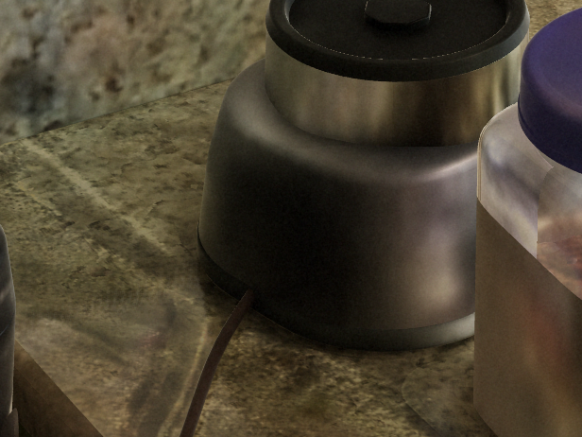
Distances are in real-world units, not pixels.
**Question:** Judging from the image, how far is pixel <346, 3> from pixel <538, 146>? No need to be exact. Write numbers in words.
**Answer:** Twenty-one centimetres.

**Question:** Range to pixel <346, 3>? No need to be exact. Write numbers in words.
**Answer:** One hundred fifty-four centimetres.

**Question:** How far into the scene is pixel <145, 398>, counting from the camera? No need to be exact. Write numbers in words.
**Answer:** One hundred forty-eight centimetres.

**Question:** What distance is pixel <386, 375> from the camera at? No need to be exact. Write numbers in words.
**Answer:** One hundred fifty centimetres.

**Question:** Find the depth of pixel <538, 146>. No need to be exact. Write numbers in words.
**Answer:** One hundred thirty-five centimetres.

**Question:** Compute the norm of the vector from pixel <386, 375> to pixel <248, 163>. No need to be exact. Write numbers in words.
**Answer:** Eleven centimetres.

